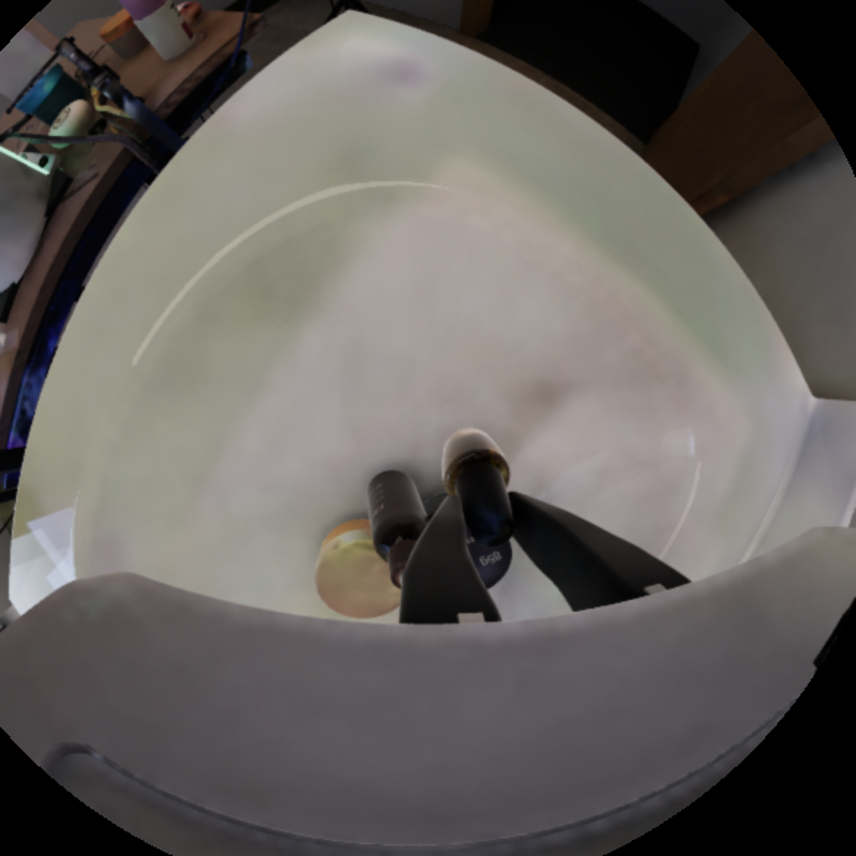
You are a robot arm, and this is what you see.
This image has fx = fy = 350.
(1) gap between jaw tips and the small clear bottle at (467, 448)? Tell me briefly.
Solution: Estimated at 2.7 cm.
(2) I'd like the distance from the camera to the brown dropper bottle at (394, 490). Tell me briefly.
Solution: Maybe 22.7 cm.
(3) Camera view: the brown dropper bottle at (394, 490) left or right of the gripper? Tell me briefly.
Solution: Left for the brown dropper bottle at (394, 490).
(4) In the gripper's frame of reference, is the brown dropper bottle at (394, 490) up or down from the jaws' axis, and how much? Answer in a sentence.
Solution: It's 2.1 cm down.
